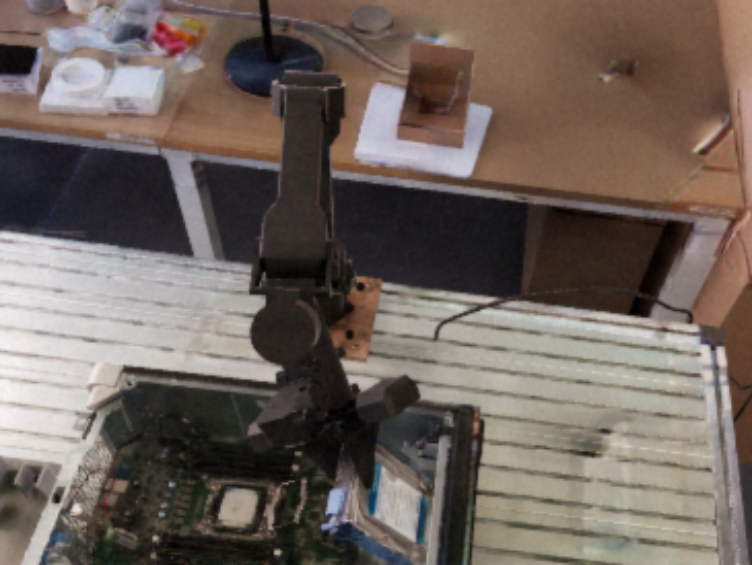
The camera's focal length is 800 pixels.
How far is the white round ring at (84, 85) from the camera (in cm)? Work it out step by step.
True size ≈ 11.7 cm
Edge pixels: (47, 83), (106, 87)
Size in pixels = √((106 − 47)² + (87 − 83)²) = 59 px
Distance = focal length × true size / size in pixels = 800 × 11.7 / 59 = 158.6 cm
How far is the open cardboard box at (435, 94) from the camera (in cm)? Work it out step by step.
True size ≈ 19.3 cm
Edge pixels: (429, 143), (442, 45)
Size in pixels = √((442 − 429)² + (143 − 45)²) = 99 px
Distance = focal length × true size / size in pixels = 800 × 19.3 / 99 = 156.0 cm
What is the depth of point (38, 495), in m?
1.014
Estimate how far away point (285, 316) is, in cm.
70.8
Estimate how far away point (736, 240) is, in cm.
163.3
